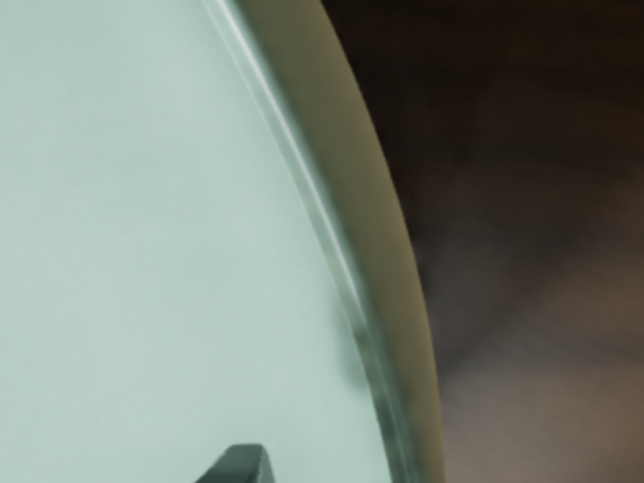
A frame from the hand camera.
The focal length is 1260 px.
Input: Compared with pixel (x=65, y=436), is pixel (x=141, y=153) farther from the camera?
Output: no
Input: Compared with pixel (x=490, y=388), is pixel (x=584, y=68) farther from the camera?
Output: no
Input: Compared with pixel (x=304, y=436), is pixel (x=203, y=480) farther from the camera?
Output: no
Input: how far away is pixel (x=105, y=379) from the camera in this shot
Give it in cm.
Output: 12.2
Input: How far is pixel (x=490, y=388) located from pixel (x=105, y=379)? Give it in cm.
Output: 5.0
